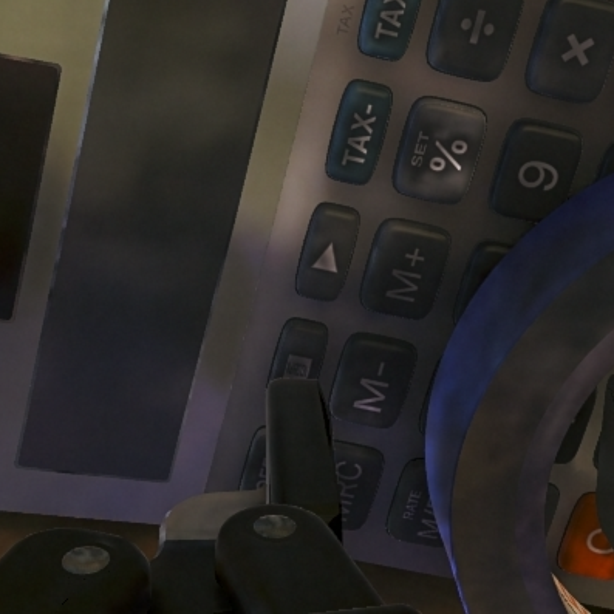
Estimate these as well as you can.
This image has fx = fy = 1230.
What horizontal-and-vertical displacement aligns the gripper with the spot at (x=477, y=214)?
0.4 cm to the right and 3.0 cm up to line up with the spot at (x=477, y=214).

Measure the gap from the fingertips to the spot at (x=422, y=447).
roughly 1.8 cm

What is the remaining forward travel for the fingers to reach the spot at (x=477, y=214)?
I'd say 1.4 cm.

